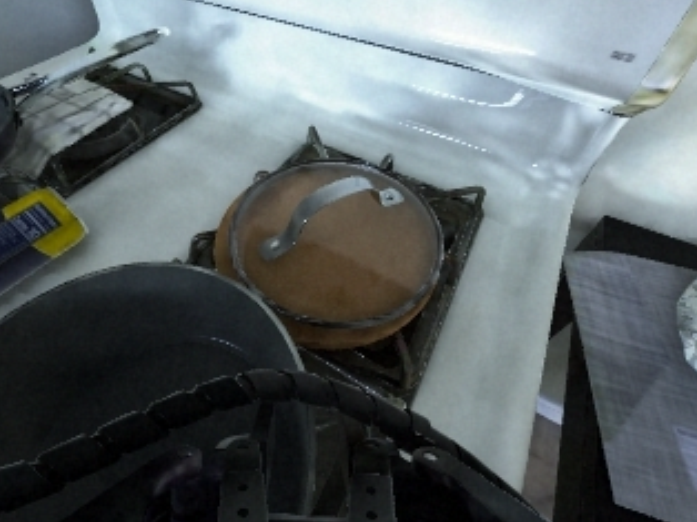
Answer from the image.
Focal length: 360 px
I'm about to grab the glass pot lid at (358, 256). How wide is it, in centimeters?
16.3 cm.
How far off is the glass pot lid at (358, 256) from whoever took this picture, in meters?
0.257 m.
